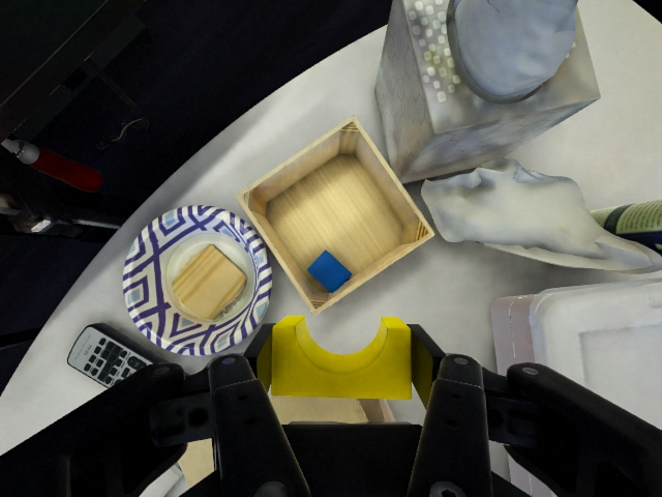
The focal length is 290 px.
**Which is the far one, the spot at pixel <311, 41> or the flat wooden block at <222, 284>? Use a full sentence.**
Between the spot at pixel <311, 41> and the flat wooden block at <222, 284>, the more distant from the lens is the spot at pixel <311, 41>.

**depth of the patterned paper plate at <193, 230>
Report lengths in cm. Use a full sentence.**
The patterned paper plate at <193, 230> appears at a camera distance of 31.5cm.

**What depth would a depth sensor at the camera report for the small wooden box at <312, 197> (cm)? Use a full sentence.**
In camera coordinates, the small wooden box at <312, 197> has a depth of 32.2cm.

